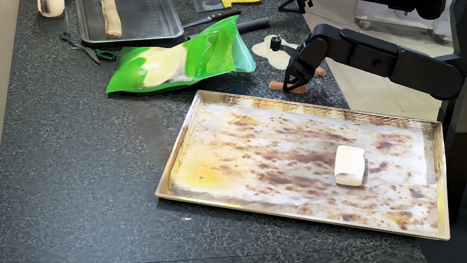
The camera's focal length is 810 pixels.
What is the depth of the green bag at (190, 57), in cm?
215.0
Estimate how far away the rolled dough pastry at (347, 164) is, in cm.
189.9
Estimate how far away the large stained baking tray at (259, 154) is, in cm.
186.2
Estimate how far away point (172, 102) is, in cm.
206.4
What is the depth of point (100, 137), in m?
1.921
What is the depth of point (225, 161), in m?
1.863
